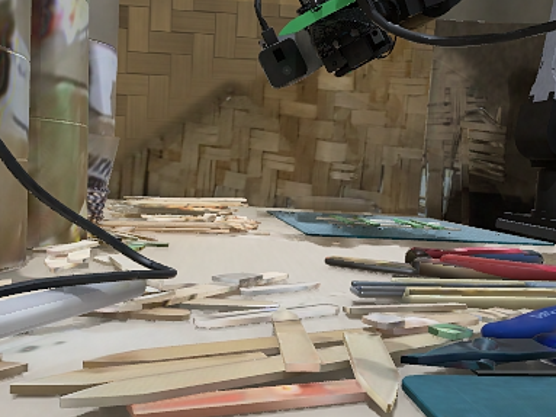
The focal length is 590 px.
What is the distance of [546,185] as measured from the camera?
72.5cm

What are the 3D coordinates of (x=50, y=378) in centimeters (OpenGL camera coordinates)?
(-4.8, -3.6, -12.5)

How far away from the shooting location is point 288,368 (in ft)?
0.425

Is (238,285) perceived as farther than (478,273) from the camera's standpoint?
No

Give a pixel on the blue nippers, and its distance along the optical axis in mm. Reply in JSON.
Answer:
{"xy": [536, 337], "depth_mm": 161}

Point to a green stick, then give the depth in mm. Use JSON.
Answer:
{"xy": [293, 25], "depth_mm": 515}

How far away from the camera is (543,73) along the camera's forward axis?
728mm

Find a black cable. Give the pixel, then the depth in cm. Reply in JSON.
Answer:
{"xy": [106, 276], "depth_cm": 17.9}

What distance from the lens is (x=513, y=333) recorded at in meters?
0.169

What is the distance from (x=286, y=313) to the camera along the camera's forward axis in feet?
0.613

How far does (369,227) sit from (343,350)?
439 mm

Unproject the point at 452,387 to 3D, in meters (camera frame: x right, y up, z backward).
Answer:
(0.039, -0.040, -0.133)

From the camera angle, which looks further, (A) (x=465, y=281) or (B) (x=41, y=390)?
(A) (x=465, y=281)

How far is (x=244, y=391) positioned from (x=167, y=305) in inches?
3.35

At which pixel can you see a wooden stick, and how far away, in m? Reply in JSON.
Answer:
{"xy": [206, 378], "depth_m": 0.124}

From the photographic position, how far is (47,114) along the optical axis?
0.323 metres

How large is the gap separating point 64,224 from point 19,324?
0.635 ft

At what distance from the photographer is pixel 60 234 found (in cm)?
33.5

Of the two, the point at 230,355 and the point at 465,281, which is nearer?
the point at 230,355

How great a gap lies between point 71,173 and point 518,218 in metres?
0.624

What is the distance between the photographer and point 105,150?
439 mm
